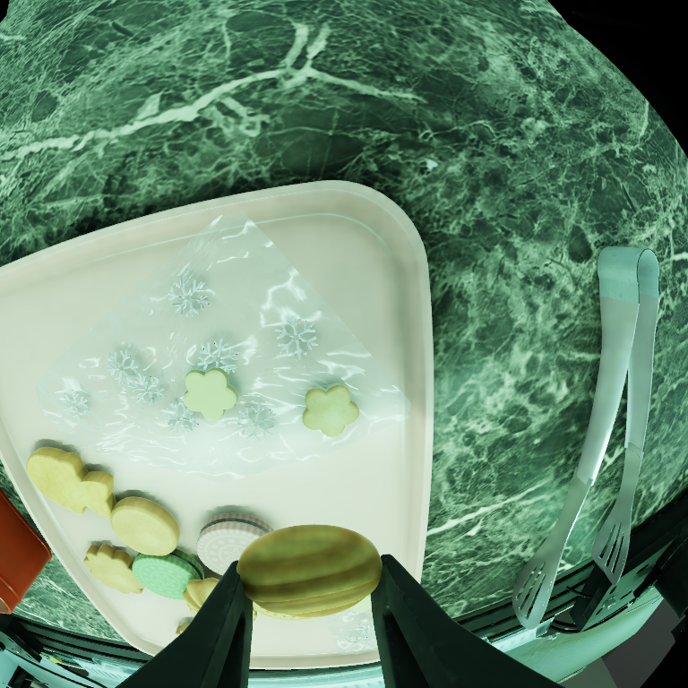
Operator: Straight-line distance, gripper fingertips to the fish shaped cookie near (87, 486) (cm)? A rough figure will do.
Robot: 12
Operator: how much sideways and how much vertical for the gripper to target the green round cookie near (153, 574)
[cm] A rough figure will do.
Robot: left 8, then down 8
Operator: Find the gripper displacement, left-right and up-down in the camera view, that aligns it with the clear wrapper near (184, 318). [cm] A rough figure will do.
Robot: left 4, then up 6
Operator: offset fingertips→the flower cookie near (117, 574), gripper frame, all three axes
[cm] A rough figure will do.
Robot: left 11, then down 9, then forward 5
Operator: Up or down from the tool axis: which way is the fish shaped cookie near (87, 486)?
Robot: down
